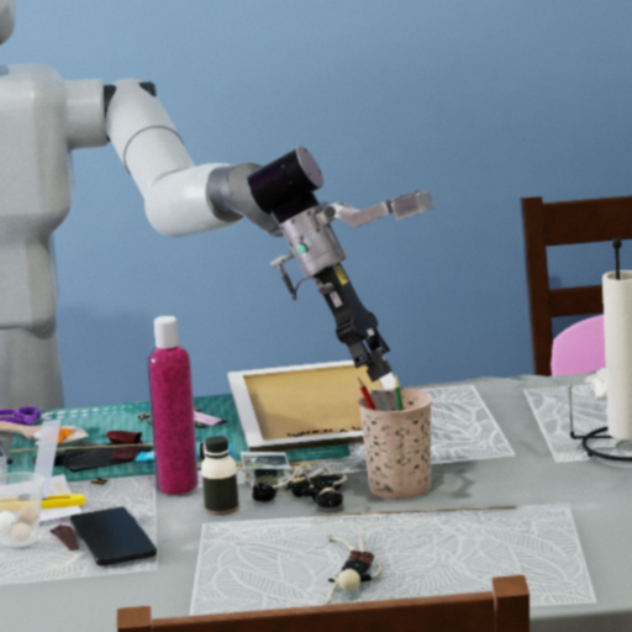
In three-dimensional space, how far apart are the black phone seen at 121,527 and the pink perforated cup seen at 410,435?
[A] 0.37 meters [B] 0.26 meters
A
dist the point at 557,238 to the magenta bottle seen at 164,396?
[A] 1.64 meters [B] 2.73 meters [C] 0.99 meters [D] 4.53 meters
C
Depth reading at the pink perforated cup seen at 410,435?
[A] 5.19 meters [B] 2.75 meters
B
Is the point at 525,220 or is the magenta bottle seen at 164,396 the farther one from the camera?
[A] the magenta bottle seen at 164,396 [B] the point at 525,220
B
